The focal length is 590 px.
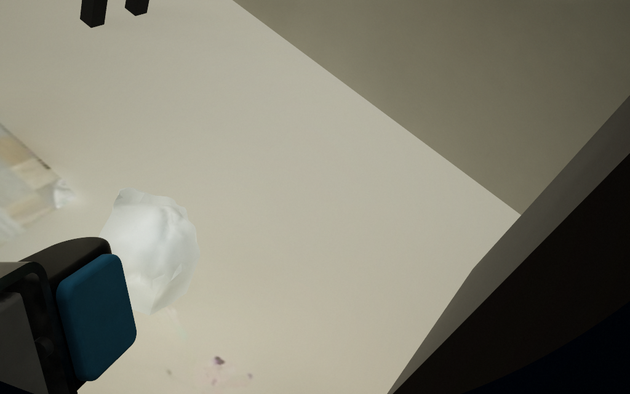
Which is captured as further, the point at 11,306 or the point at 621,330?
the point at 11,306

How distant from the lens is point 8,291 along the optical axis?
0.11m

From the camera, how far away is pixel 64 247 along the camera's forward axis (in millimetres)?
129

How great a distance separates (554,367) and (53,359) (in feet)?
0.38

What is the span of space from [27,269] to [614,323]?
0.11m

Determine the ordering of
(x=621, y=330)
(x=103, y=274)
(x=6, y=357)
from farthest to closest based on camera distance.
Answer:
1. (x=103, y=274)
2. (x=6, y=357)
3. (x=621, y=330)

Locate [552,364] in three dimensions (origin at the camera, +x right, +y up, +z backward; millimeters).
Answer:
(7, -5, -16)

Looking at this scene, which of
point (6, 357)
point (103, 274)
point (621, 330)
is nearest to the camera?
point (621, 330)

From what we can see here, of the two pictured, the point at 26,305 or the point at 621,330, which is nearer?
the point at 621,330

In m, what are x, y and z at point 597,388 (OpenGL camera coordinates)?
(0.008, -0.005, -0.017)

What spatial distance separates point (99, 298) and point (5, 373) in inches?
0.94

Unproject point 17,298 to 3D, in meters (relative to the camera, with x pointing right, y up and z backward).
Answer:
(-0.051, -0.018, -0.103)

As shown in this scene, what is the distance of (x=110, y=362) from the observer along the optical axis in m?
0.12

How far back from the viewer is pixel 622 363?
0.02 meters

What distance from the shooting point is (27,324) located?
0.10 m

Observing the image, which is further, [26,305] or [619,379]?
[26,305]

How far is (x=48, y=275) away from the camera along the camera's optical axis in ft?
0.37

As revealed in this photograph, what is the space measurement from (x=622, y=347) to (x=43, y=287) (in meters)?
0.11

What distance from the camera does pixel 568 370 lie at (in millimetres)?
17

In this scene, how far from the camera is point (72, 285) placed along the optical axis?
112mm

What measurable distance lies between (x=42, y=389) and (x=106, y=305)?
0.02 m

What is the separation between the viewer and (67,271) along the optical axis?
116 millimetres
